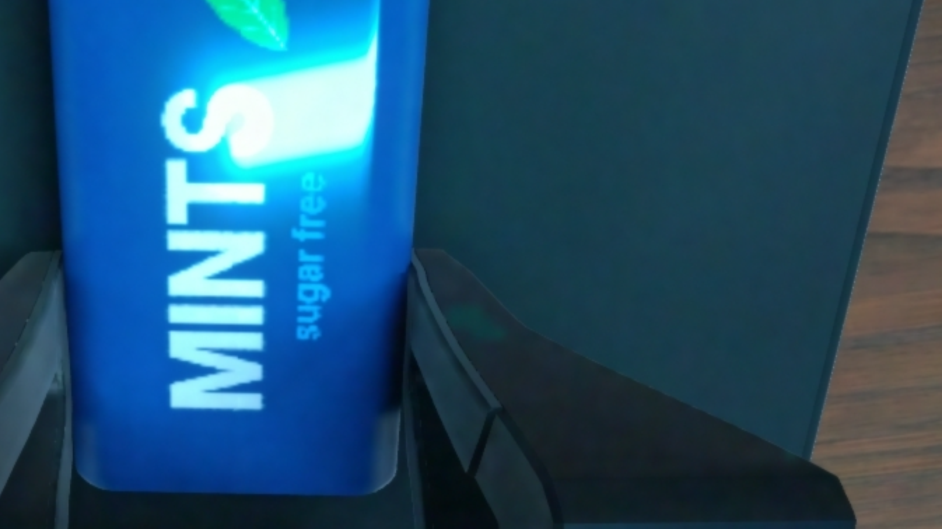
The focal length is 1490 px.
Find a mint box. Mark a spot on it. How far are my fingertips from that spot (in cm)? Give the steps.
Where the fingertips would meet: pixel (237, 303), depth ≈ 18.0 cm
Mint box: pixel (244, 77), depth ≈ 15.3 cm
Forward = object depth - fingertip depth = 15.3 - 18.0 = -2.7 cm
Right of the fingertips ≈ 0.1 cm
Down from the fingertips ≈ -2.7 cm
Distance = √(forward² + right² + down²) = √((-2.7)² + 0.1² + (-2.7)²) = 3.8 cm
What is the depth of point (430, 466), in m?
0.162
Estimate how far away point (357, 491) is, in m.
0.178
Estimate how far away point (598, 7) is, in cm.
17.8
